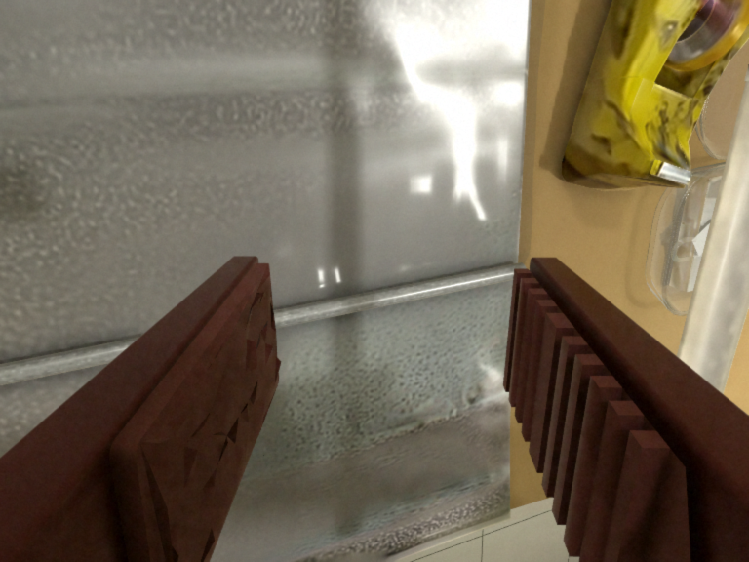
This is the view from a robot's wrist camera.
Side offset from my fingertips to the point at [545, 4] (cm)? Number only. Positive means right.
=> 8.2
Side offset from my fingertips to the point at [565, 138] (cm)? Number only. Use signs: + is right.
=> 10.4
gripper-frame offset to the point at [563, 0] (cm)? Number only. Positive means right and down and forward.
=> 9.2, -8.2, 23.5
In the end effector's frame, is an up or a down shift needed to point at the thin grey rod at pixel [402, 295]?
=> down
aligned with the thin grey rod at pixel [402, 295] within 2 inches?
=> no
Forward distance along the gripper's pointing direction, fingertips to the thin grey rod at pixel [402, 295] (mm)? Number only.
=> 187
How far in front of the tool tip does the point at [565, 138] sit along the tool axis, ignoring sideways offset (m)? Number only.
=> 0.239
